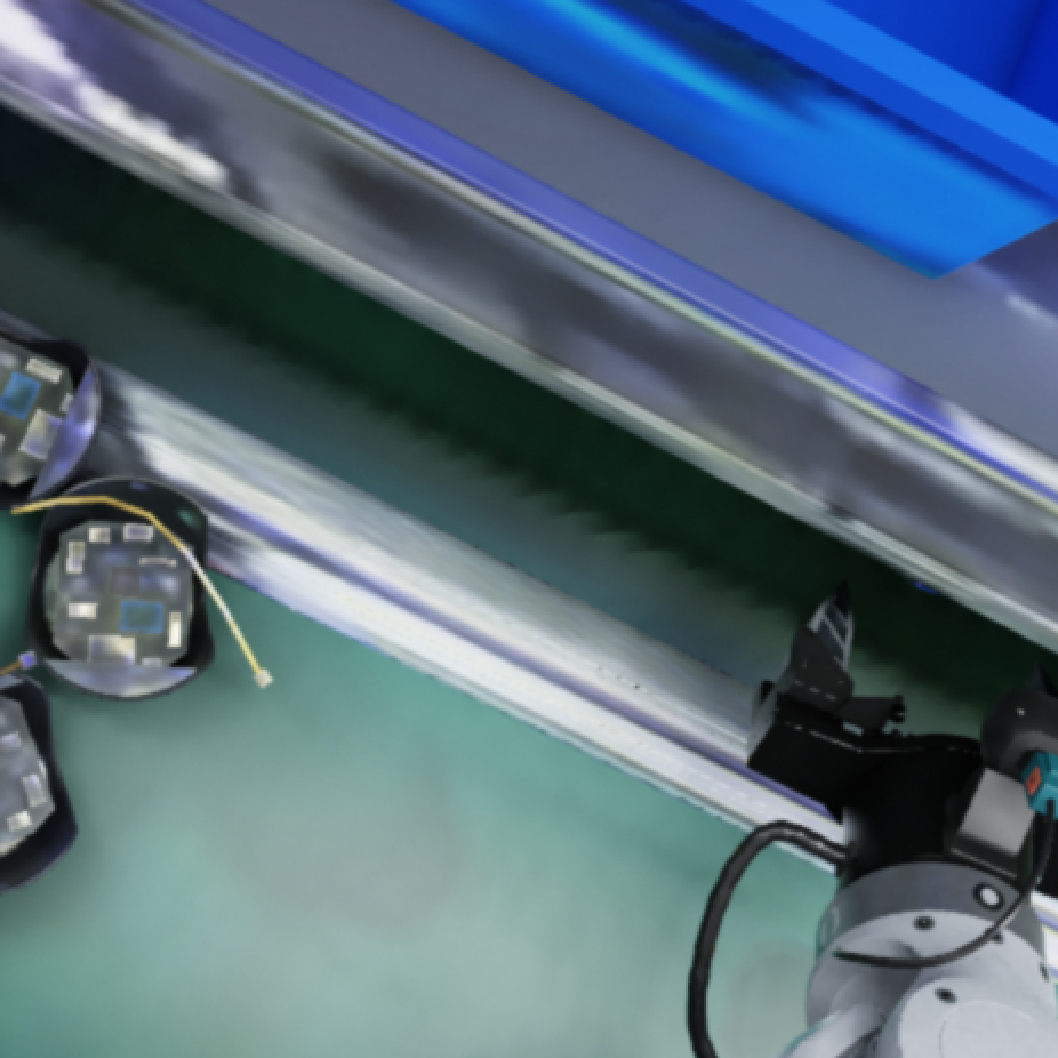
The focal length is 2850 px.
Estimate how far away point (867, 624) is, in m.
1.143
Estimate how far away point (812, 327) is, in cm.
88.1
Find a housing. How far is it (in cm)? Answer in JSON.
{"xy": [179, 508], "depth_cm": 104.6}
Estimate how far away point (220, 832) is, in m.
1.052
